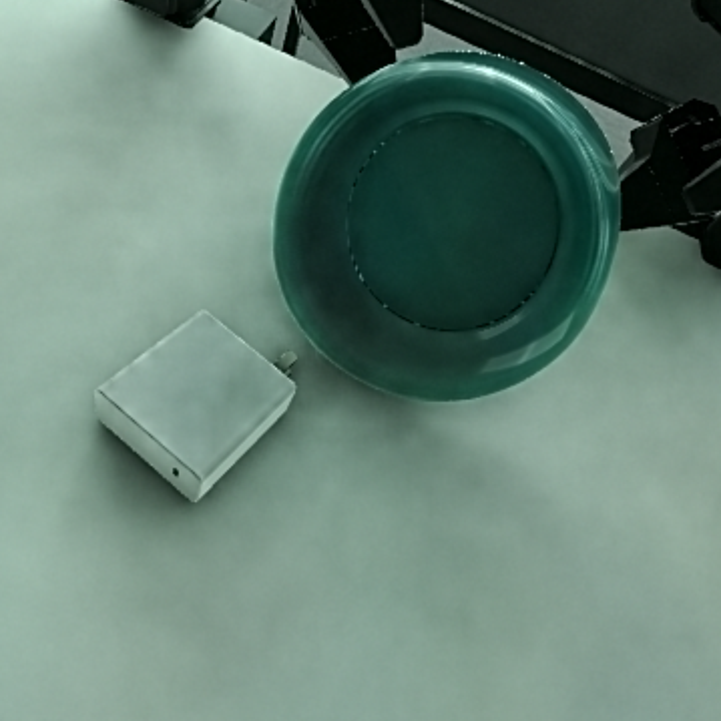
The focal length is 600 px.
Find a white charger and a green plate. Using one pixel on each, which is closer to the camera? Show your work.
White charger: pixel (195, 426), depth ≈ 24.4 cm
Green plate: pixel (438, 213), depth ≈ 28.7 cm
Comparison: 24.4 < 28.7
Closer to the camera: white charger
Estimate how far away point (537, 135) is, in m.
0.288
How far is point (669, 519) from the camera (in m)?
0.320
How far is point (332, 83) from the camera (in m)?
0.467
